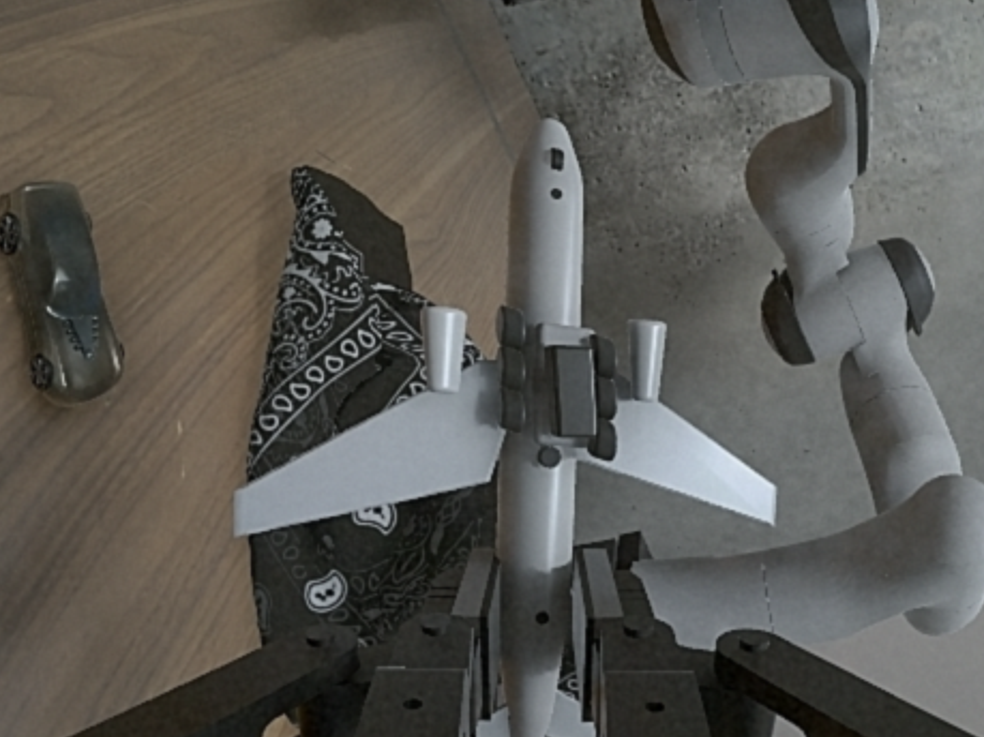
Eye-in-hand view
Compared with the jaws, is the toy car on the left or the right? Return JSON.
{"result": "left"}
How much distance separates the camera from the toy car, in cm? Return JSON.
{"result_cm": 19.6}
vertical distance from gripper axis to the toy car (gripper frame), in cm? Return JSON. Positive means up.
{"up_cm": 7.2}
